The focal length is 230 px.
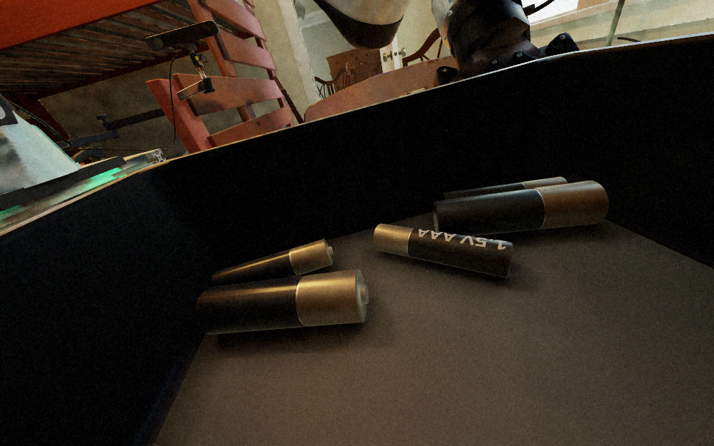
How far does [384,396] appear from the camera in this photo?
1.89 inches

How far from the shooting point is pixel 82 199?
0.061 metres

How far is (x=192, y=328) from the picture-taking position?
7.3cm

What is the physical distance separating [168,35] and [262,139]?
79.3 centimetres

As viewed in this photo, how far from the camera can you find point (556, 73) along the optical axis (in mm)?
86

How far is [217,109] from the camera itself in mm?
912

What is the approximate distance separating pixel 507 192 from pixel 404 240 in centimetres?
3.8

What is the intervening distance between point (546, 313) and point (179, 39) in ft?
2.896

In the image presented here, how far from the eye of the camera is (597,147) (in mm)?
77

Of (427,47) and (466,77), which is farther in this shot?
(427,47)

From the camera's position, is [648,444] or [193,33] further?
[193,33]

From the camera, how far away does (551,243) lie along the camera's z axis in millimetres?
72

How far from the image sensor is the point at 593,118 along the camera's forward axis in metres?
0.077

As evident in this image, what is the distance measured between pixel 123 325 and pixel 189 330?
0.018m

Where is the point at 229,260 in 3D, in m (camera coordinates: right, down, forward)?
(-0.056, 0.017, 0.101)

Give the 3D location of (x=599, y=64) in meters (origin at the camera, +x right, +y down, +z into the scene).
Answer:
(0.078, -0.051, 0.074)

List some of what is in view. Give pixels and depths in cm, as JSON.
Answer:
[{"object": "dining chair", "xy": [420, 51], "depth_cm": 122.4}, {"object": "large battery", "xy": [244, 300], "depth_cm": 6.3}]

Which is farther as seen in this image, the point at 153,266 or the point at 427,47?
the point at 427,47
